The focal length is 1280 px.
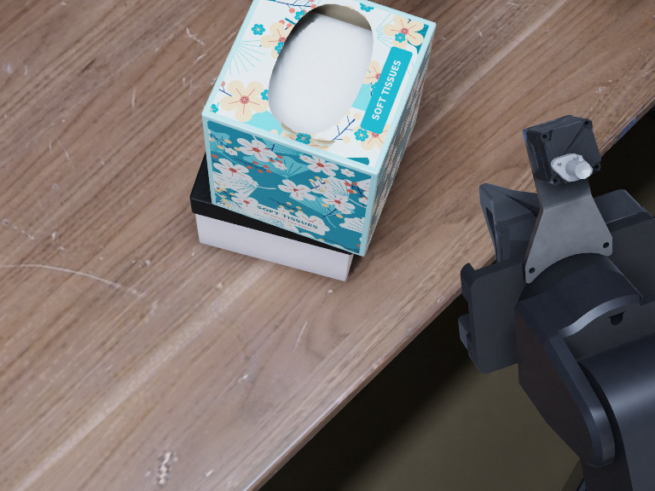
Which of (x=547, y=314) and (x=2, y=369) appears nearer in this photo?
(x=547, y=314)

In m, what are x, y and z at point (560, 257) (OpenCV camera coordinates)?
(0.113, 0.006, 0.620)

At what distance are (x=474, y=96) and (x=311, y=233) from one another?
8.93 inches

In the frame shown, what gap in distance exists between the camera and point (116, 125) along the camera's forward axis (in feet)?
3.240

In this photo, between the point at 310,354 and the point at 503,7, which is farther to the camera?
the point at 503,7

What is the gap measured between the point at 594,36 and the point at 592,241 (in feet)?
1.488

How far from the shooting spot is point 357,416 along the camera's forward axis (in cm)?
179.7

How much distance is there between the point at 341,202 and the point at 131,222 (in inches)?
8.88

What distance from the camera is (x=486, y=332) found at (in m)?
0.636

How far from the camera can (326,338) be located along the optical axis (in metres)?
0.927

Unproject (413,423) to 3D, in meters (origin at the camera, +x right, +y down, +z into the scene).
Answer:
(0.121, 0.250, 1.796)

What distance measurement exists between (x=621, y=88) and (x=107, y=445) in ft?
1.594

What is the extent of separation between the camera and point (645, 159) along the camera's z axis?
1.967 m

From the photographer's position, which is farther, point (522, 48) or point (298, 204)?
point (522, 48)

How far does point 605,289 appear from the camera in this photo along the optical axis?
1.935 feet

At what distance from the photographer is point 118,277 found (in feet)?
3.083

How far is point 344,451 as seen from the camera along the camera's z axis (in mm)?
1777

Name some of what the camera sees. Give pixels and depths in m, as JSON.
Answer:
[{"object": "teal floral tissue box", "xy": [309, 151], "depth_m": 0.746}]
